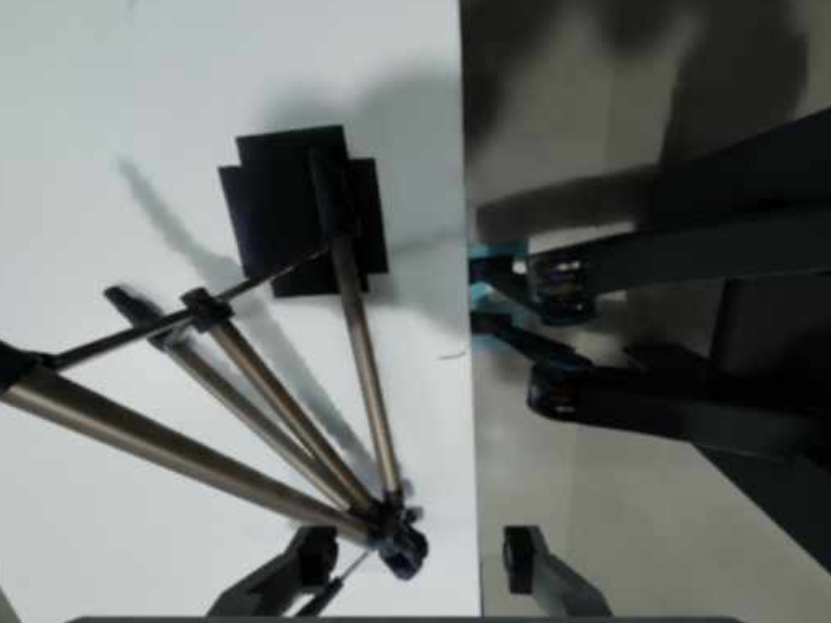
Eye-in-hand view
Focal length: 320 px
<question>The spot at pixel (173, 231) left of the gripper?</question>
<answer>yes</answer>
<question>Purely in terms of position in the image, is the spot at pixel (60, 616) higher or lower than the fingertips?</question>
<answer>lower</answer>
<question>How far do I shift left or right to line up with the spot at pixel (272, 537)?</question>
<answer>left 9 inches</answer>
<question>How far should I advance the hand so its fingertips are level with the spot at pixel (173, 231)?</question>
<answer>9 inches</answer>
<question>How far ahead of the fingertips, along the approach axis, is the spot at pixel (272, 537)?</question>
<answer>11 inches</answer>
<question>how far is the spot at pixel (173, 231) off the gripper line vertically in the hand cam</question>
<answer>up 6 inches</answer>
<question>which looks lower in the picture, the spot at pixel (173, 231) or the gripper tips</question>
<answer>the gripper tips</answer>
